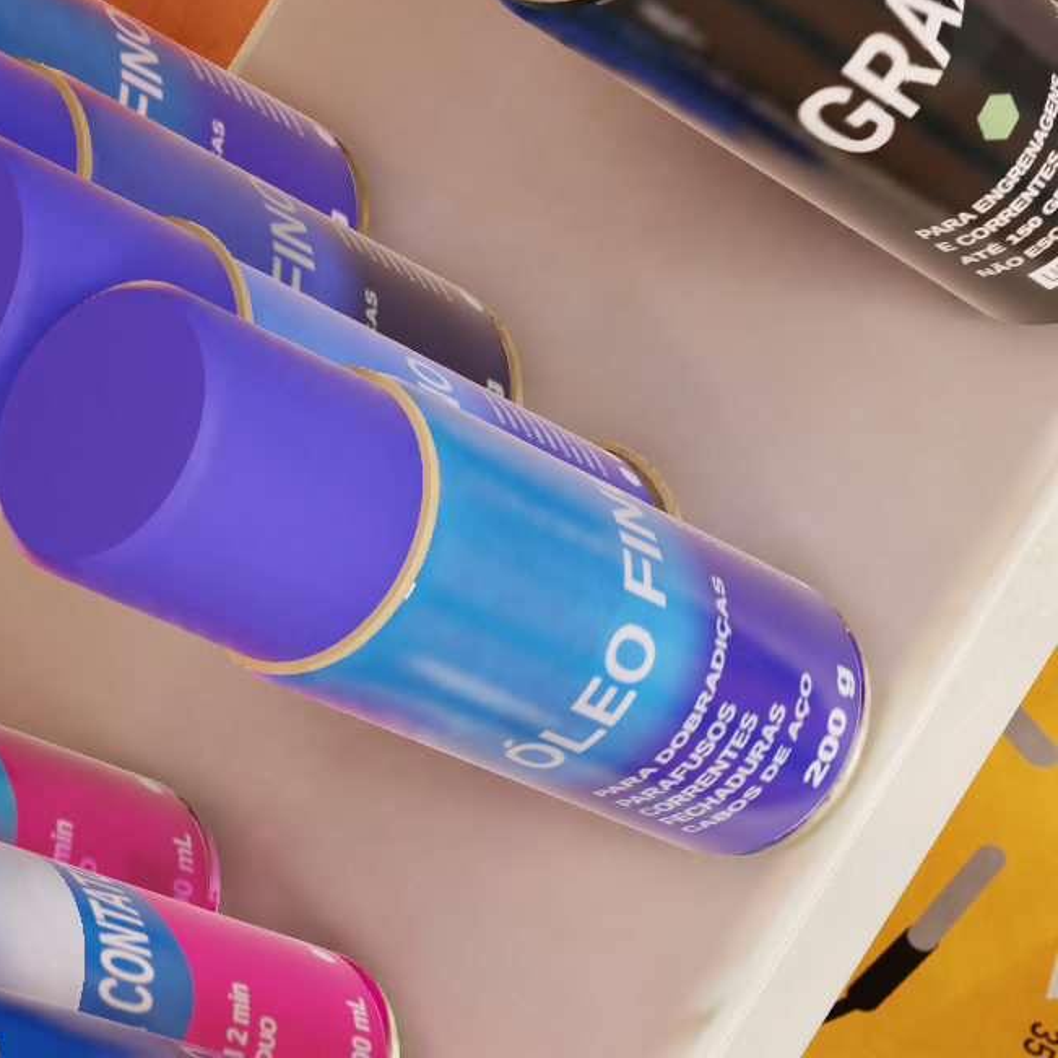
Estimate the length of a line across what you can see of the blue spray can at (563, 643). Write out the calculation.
Actual size: about 5.5 cm
Edges: (503, 774), (632, 495)
Size in pixels = sqrt((632 - 503)^2 + (774 - 495)^2) = 307 px
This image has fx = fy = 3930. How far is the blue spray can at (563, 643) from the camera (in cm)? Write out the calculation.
Distance from the camera = focal length * actual size / size in pixels = 3930 * 5.5 / 307 = 70.4 cm
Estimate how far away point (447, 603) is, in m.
0.660
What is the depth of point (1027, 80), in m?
0.698
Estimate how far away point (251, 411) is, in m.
0.625
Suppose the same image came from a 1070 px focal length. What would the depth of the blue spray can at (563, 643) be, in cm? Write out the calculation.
Distance from the camera = focal length * actual size / size in pixels = 1070 * 5.5 / 307 = 19.2 cm
